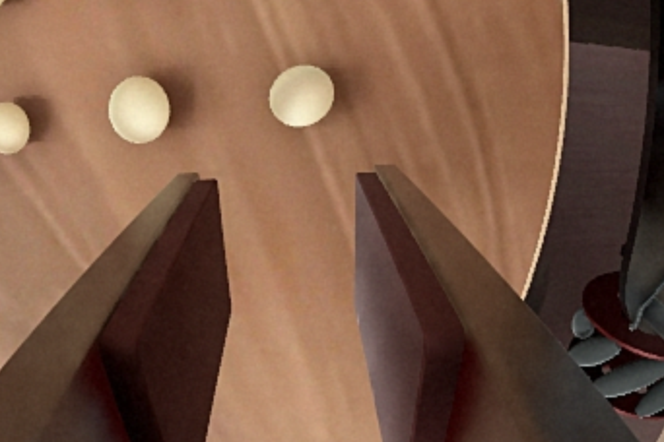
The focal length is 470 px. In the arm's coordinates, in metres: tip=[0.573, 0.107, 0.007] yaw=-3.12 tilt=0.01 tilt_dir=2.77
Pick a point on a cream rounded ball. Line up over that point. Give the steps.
Cream rounded ball: pixel (6, 134)
Where the gripper would land: (289, 177)
Error right in the image ≈ -0.064 m
Error up in the image ≈ 0.017 m
Image right, in the arm's axes = (cos(yaw), sin(yaw)) = (cos(-3.12), sin(-3.12)) = (-1.000, -0.022)
Image up, in the arm's axes = (-sin(yaw), cos(yaw)) = (0.022, -1.000)
Move = error right × image right + error up × image up = -0.064 × (-1.000, -0.022) + 0.017 × (0.022, -1.000) = (0.064, -0.016) m
New position = tip + move = (0.573, 0.107) + (0.064, -0.016) = (0.637, 0.091) m
Distance to move = √(0.064² + (-0.016)²) = 0.066 m
Lined up to begin with (within 0.02 m)? 0.066 ≥ 0.02, so no
